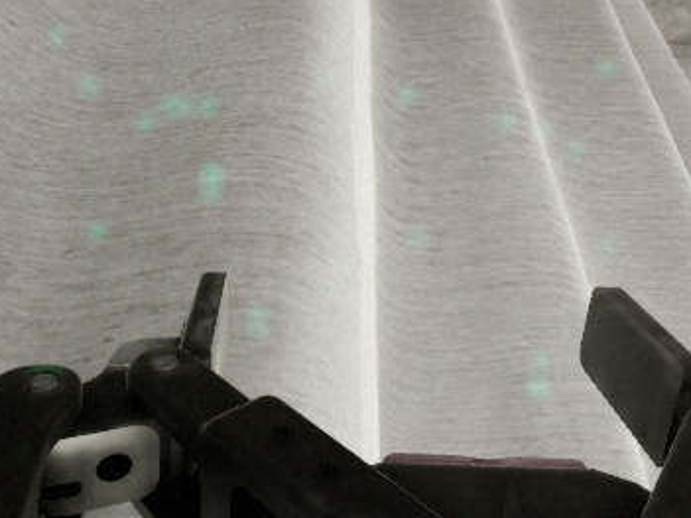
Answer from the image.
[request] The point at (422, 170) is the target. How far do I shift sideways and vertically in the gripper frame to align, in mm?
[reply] Shift 89 mm to the right and 89 mm down.
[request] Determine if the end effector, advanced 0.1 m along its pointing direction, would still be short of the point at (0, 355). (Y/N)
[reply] N
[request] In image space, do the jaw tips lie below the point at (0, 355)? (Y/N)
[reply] N.
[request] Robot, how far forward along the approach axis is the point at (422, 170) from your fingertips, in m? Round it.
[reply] About 0.42 m.
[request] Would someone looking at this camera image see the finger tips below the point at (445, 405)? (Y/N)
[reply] N.
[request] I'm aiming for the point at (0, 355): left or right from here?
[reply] For the point at (0, 355), it's left.
